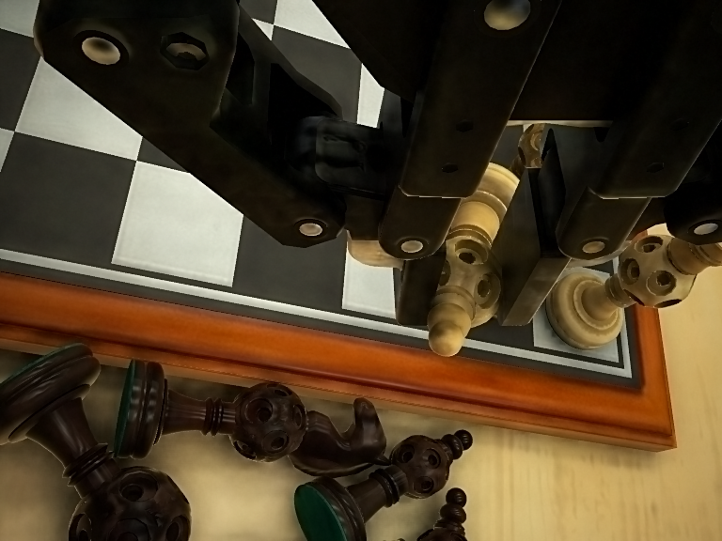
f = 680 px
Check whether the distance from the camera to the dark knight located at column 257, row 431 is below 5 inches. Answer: No
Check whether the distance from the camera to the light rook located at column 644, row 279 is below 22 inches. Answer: Yes
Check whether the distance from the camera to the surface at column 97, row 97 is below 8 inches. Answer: Yes
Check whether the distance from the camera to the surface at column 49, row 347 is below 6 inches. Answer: No
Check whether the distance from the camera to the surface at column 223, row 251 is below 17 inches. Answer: Yes
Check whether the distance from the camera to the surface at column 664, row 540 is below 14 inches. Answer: Yes
